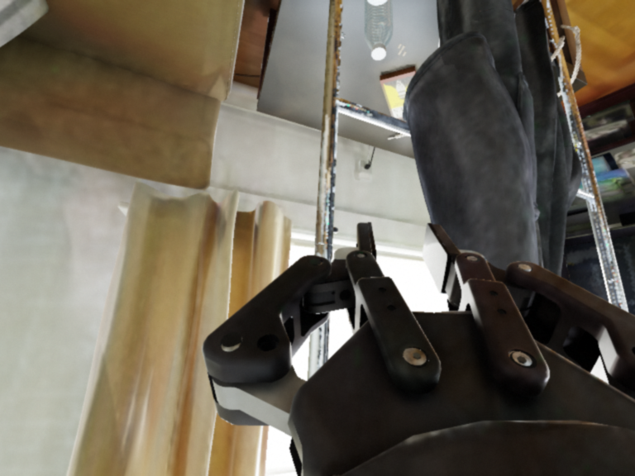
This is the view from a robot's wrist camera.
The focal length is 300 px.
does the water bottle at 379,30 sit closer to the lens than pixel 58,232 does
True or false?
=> true
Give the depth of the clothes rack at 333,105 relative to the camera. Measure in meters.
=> 0.446 meters.
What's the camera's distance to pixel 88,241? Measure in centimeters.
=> Depth: 118.8 centimeters.
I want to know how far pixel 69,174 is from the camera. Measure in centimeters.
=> It's 123.2 centimeters away.
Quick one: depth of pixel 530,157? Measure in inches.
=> Its depth is about 10.5 inches.
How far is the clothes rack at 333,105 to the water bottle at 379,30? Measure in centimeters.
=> About 29.0 centimeters, straight-line.
